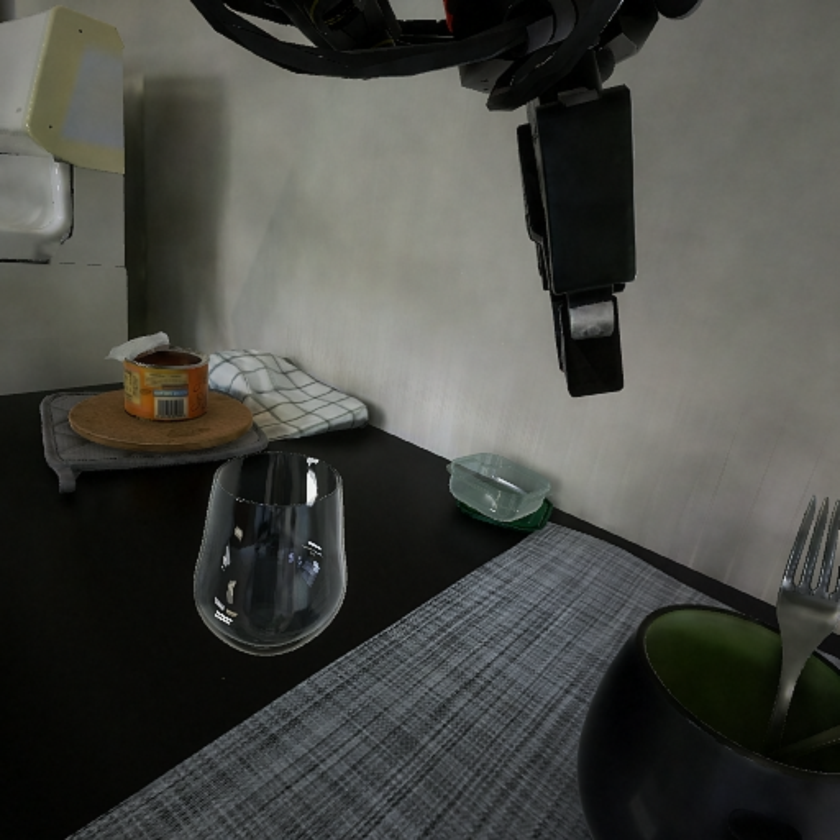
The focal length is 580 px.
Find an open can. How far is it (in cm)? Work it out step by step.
Pixel: (174, 374)
Opposite edges: (124, 389), (207, 367)
Size in pixels = √((207 − 124)² + (389 − 367)²) = 86 px
Actual size ≈ 8.6 cm
Distance from the camera = focal length × actual size / size in pixels = 580 × 8.6 / 86 = 58.0 cm
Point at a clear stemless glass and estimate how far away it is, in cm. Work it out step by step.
Pixel: (286, 598)
Opposite edges: (269, 451), (269, 655)
Size in pixels = 655 − 451 = 204 px
Actual size ≈ 11.9 cm
Distance from the camera = focal length × actual size / size in pixels = 580 × 11.9 / 204 = 33.8 cm
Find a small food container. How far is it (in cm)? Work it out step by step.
Pixel: (476, 488)
Opposite edges: (451, 463), (539, 508)
Size in pixels = √((539 − 451)² + (508 − 463)²) = 99 px
Actual size ≈ 9.6 cm
Distance from the camera = focal length × actual size / size in pixels = 580 × 9.6 / 99 = 56.2 cm
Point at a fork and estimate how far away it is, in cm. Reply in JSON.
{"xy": [803, 619], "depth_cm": 25.1}
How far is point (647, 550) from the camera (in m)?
0.542
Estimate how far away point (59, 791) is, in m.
0.254
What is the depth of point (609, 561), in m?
0.496
